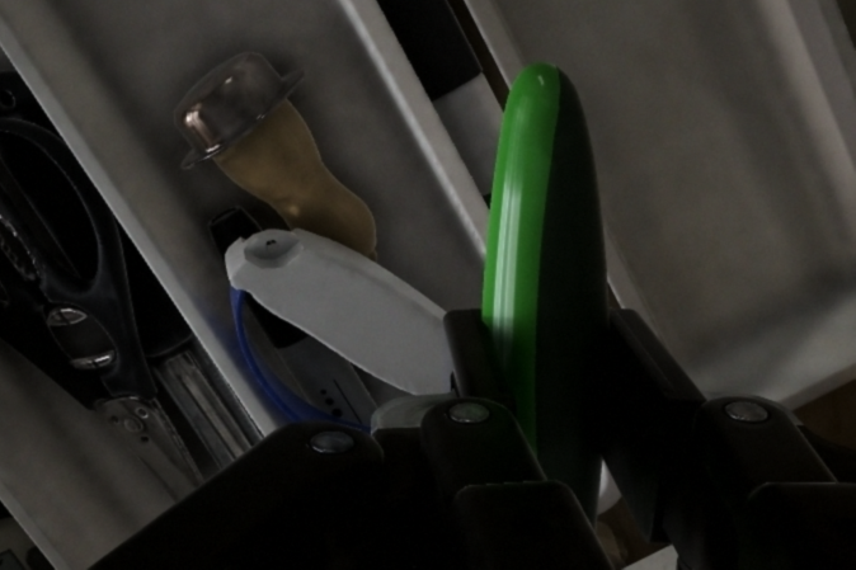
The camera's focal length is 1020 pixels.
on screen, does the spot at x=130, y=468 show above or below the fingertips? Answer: Below
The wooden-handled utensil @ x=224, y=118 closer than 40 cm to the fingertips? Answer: Yes
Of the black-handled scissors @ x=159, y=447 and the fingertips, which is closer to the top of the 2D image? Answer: The fingertips
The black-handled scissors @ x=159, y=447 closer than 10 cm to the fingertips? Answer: No
